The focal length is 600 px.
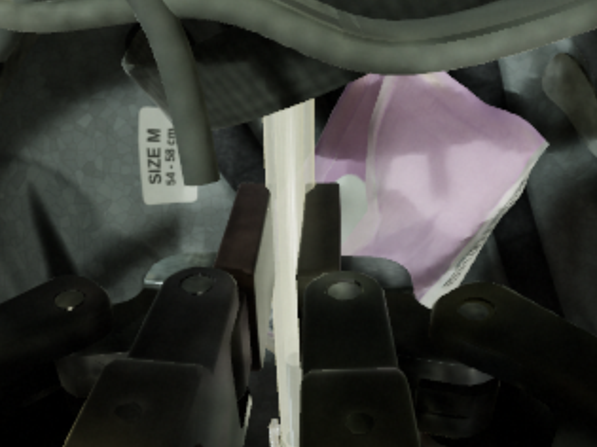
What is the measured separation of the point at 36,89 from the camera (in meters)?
0.161

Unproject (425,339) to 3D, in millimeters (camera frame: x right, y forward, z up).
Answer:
(18, 84, -17)

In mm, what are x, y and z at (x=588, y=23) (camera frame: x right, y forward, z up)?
(34, 62, 22)

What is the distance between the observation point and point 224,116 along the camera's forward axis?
98 mm

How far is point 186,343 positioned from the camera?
0.076 meters

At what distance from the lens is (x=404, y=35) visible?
2.68 inches

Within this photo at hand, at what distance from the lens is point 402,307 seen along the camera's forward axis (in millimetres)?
91

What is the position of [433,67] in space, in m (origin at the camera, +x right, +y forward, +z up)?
(0.015, 0.065, 0.017)

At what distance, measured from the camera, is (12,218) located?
161mm

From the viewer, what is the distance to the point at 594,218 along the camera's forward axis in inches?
6.72

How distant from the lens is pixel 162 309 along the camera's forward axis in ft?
0.272

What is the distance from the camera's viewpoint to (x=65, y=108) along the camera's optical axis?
17.1 centimetres

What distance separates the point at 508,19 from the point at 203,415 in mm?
58
